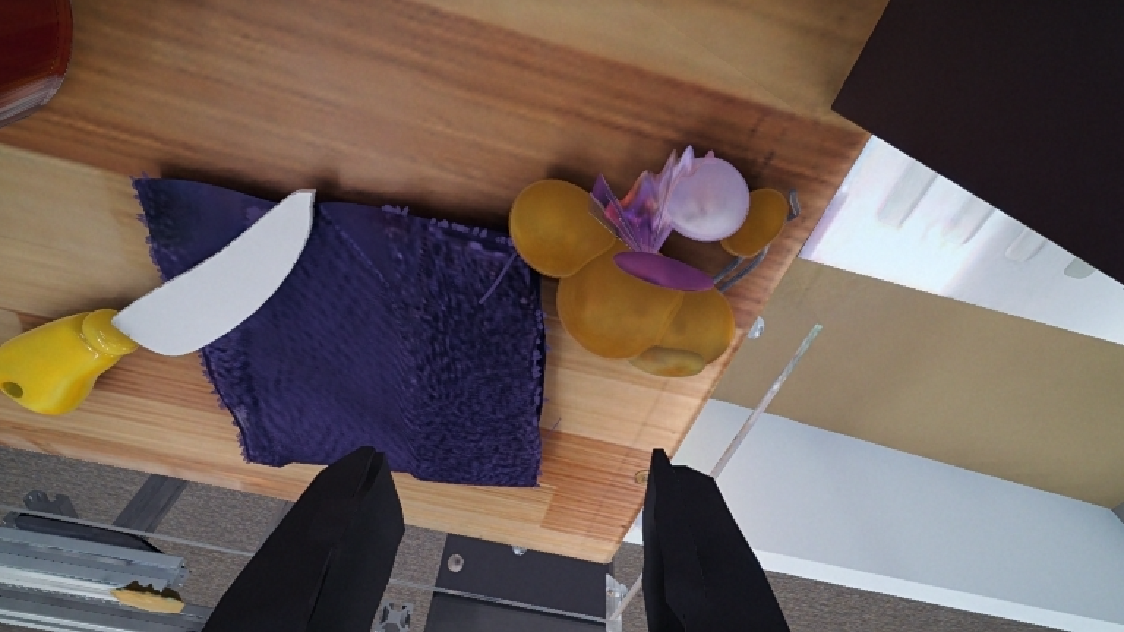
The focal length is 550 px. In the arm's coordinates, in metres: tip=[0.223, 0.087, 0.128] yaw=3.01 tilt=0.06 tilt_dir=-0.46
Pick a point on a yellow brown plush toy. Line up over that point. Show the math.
Yellow brown plush toy: at (637, 303)
Going straight down, the gripper lands at: (539, 341)
Gap right in the picture ≈ 0.024 m
Gap up in the picture ≈ 0.021 m
Picture right, in the arm's axes = (cos(yaw), sin(yaw)) = (cos(3.01), sin(3.01)) = (-0.991, 0.131)
Picture up, in the arm's axes = (-sin(yaw), cos(yaw)) = (-0.131, -0.991)
Move = gap right × picture right + gap up × picture up = 0.024 × (-0.991, 0.131) + 0.021 × (-0.131, -0.991) = (-0.027, -0.018) m
New position = tip + move = (0.223, 0.087) + (-0.027, -0.018) = (0.196, 0.069) m
Distance to move = √((-0.027)² + (-0.018)²) = 0.032 m
Lined up to begin with (within 0.02 m)? 0.032 ≥ 0.02, so no
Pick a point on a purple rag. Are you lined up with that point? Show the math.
Purple rag: at (447, 394)
Going straight down, the gripper lands at: (539, 341)
Gap right in the picture ≈ -0.028 m
Gap up in the picture ≈ -0.022 m
Picture right, in the arm's axes = (cos(yaw), sin(yaw)) = (cos(3.01), sin(3.01)) = (-0.991, 0.131)
Picture up, in the arm's axes = (-sin(yaw), cos(yaw)) = (-0.131, -0.991)
Move = gap right × picture right + gap up × picture up = -0.028 × (-0.991, 0.131) + (-0.022) × (-0.131, -0.991) = (0.031, 0.018) m
New position = tip + move = (0.223, 0.087) + (0.031, 0.018) = (0.254, 0.105) m
Distance to move = √(0.031² + 0.018²) = 0.036 m
Lined up (within 0.02 m)? 0.036 ≥ 0.02, so no
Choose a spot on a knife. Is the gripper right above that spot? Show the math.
Knife: at (195, 296)
Going straight down, the gripper lands at: (539, 341)
Gap right in the picture ≈ -0.097 m
Gap up in the picture ≈ 0.007 m
Picture right, in the arm's axes = (cos(yaw), sin(yaw)) = (cos(3.01), sin(3.01)) = (-0.991, 0.131)
Picture up, in the arm's axes = (-sin(yaw), cos(yaw)) = (-0.131, -0.991)
Move = gap right × picture right + gap up × picture up = -0.097 × (-0.991, 0.131) + 0.007 × (-0.131, -0.991) = (0.095, -0.020) m
New position = tip + move = (0.223, 0.087) + (0.095, -0.020) = (0.318, 0.067) m
Distance to move = √(0.095² + (-0.020)²) = 0.097 m
Lined up (within 0.02 m)? 0.097 ≥ 0.02, so no
